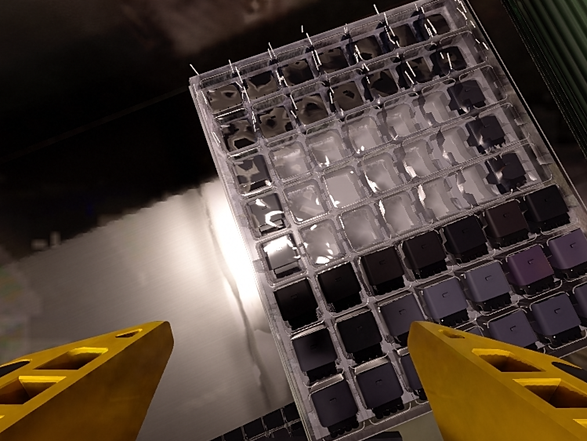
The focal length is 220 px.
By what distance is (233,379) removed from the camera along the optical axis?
346mm

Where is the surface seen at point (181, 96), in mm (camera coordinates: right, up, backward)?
(-212, 234, -416)

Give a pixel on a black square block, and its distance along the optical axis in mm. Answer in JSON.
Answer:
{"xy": [553, 213], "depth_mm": 291}

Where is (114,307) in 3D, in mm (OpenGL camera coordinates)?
(-299, -145, -364)

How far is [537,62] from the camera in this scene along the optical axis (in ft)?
0.887

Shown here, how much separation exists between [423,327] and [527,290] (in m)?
0.331

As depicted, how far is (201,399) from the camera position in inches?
13.49

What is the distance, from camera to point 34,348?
356mm

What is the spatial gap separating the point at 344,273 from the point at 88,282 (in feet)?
1.393

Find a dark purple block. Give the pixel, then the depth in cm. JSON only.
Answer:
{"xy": [534, 261], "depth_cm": 28.0}

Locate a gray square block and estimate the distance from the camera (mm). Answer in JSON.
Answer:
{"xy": [490, 294], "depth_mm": 277}

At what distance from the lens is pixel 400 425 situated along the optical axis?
1.043 metres

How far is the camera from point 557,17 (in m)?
0.239

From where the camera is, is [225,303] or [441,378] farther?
[225,303]

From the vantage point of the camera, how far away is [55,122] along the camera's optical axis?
386mm

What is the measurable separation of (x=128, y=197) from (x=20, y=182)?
200 millimetres

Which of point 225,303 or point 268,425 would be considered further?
point 268,425

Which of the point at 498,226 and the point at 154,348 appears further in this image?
the point at 498,226

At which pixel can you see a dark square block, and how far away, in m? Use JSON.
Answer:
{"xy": [343, 287], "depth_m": 0.280}

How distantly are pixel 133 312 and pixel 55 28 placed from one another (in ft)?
1.314

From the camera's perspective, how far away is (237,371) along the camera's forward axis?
348 mm
